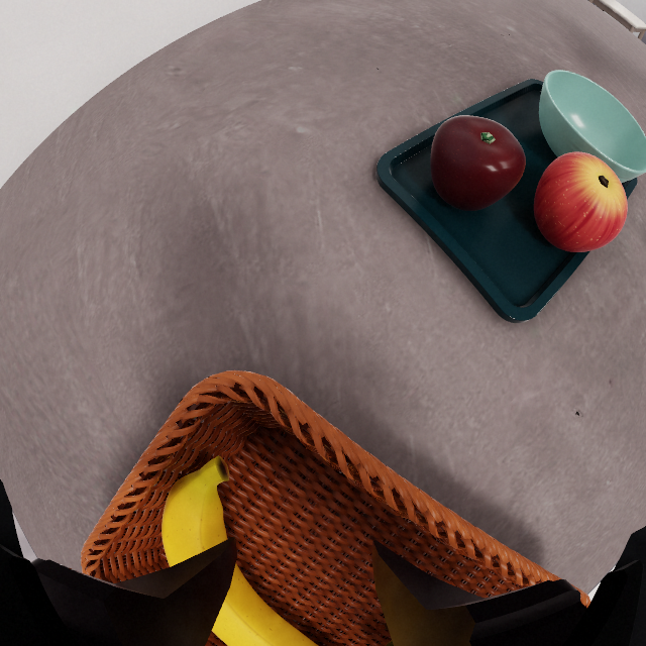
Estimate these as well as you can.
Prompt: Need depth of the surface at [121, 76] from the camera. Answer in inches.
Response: I'd estimate 12.0 in.

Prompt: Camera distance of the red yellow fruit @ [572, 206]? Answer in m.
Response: That's 0.155 m.

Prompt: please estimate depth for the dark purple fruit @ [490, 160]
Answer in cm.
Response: 15.7 cm.

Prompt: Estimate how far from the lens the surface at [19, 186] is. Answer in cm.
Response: I'd say 28.1 cm.

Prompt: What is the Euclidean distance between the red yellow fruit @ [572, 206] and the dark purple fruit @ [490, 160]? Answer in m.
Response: Best guess: 0.062 m.

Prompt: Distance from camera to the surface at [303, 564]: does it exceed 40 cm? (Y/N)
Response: N

